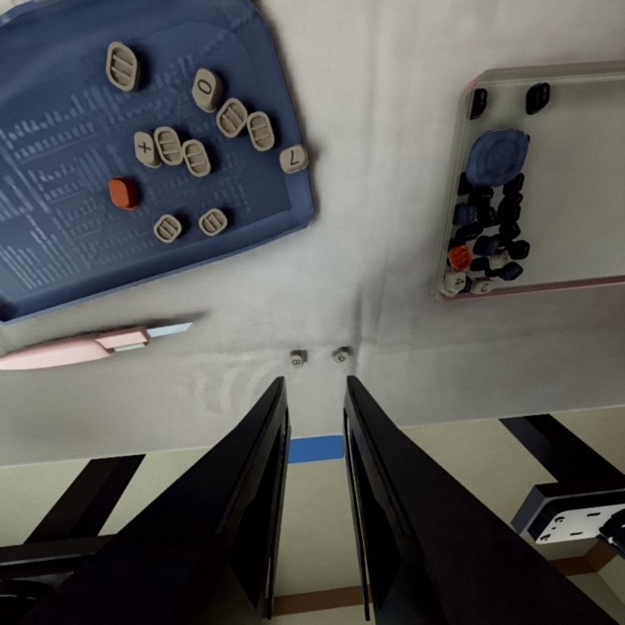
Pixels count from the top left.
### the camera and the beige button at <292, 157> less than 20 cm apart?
Yes

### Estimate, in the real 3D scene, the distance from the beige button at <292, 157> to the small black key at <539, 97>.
9.6 cm

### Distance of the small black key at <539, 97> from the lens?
8.6 cm

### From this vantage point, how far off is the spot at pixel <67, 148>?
8.5 cm

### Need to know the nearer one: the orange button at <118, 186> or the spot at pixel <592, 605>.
The spot at pixel <592, 605>

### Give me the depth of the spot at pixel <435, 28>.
8.1 cm

